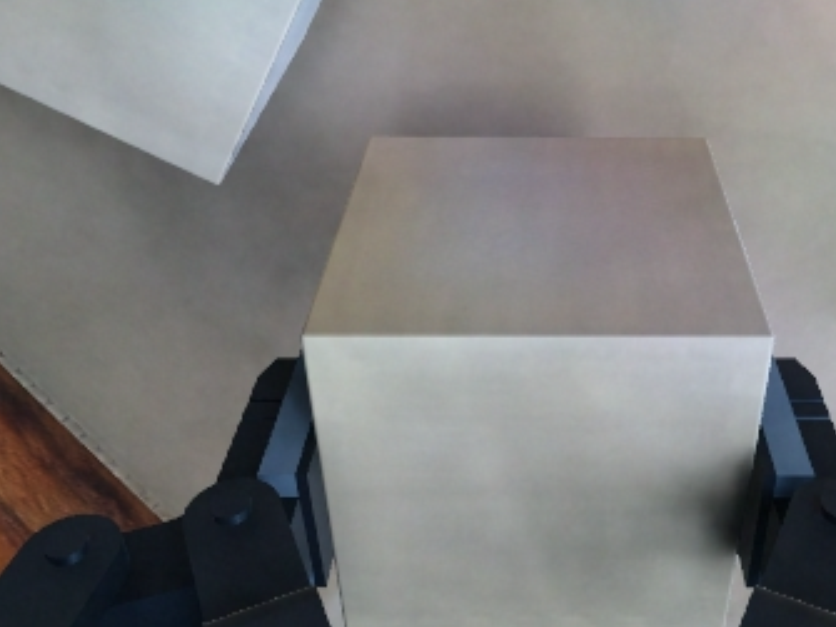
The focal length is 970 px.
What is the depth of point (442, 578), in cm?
14.7
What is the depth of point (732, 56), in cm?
19.5
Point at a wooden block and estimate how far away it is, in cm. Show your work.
Location: (607, 388)
Edges: (307, 385), (766, 385)
Span in pixels = 766 - 307 = 459 px
Physical span: about 6.0 cm
Distance = focal length * physical span / span in pixels = 970 * 6.0 / 459 = 12.7 cm
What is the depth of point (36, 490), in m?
0.285
